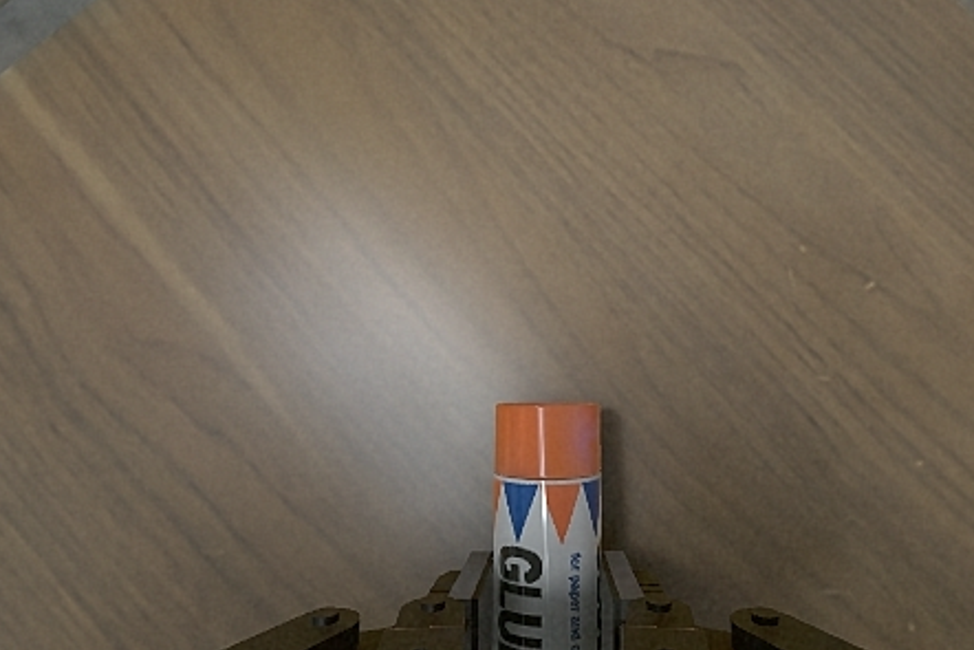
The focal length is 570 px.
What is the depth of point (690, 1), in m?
0.18
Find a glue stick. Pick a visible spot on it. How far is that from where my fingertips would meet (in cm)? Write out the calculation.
Where the fingertips would meet: at (547, 600), depth ≈ 14.4 cm
Glue stick: at (552, 499), depth ≈ 13.2 cm
Forward = object depth - fingertip depth = 13.2 - 14.4 = -1.2 cm
Right of the fingertips ≈ 0.1 cm
Down from the fingertips ≈ -2.9 cm
Straight-line distance = √(forward² + right² + down²) = √((-1.2)² + 0.1² + (-2.9)²) = 3.1 cm
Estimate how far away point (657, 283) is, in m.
0.17
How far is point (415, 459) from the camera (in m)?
0.17
